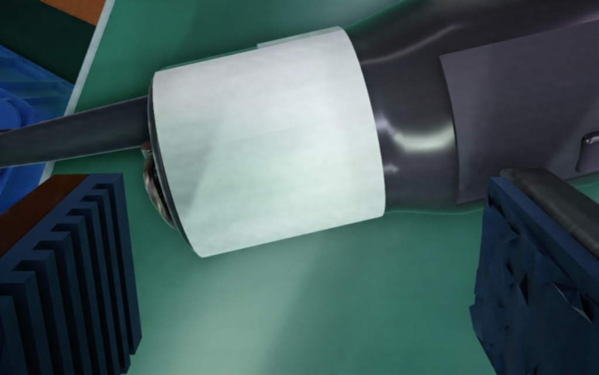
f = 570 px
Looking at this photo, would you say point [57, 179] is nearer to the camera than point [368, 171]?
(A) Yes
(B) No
A
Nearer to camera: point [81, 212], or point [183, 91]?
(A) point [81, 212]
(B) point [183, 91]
A
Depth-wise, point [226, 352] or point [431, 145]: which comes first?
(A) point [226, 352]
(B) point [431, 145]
B
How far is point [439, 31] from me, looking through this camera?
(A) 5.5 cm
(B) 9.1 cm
B
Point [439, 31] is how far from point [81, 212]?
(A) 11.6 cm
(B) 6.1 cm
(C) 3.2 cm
B
